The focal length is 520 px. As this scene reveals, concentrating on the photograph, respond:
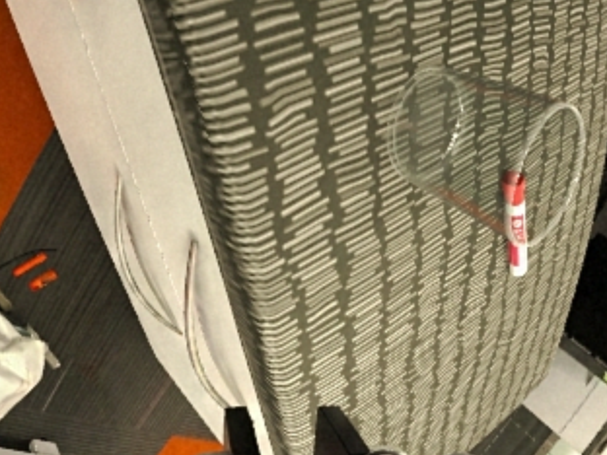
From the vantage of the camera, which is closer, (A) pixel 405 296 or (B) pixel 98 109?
(A) pixel 405 296

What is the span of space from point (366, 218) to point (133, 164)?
0.198 m

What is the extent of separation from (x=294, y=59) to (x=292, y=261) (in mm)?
114

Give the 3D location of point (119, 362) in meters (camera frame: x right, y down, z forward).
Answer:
(-0.367, 0.269, 0.974)

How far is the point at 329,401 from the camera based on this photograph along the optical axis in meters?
0.388

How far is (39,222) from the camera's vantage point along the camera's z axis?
761 mm

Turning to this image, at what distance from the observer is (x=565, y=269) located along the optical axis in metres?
0.600

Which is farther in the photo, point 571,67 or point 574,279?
point 574,279

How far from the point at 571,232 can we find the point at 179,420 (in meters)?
0.964

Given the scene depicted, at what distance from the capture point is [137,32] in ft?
0.866

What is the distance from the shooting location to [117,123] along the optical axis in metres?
0.384

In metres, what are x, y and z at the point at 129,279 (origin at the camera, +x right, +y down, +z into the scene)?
(-0.174, 0.050, 0.501)

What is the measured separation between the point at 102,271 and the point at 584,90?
2.568 feet

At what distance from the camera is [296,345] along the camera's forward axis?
33.5cm

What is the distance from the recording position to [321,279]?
320mm

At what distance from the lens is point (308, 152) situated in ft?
0.895
